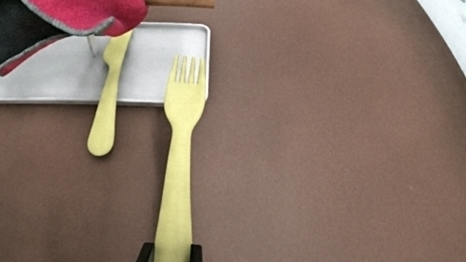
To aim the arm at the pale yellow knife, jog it 0.064m left and 0.067m up.
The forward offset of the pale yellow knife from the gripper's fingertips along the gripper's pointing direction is 0.089m.
